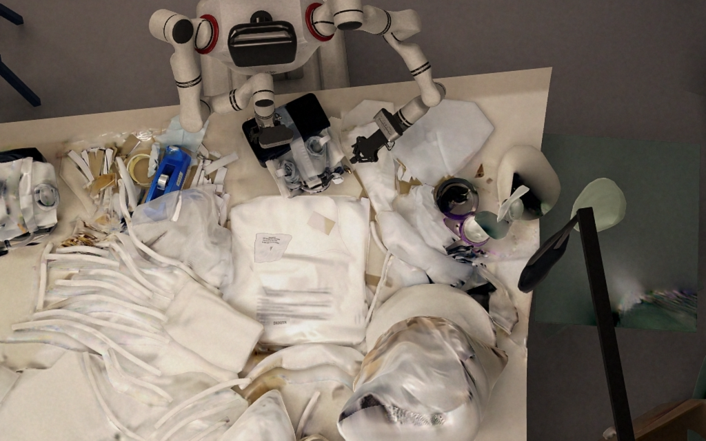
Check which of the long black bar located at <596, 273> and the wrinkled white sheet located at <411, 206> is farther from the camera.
wrinkled white sheet
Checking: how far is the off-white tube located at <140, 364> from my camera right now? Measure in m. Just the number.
3.84
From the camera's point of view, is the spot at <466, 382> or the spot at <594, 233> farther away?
spot at <466, 382>
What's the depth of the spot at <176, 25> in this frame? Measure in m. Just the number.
3.48
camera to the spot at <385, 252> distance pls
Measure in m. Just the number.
3.95
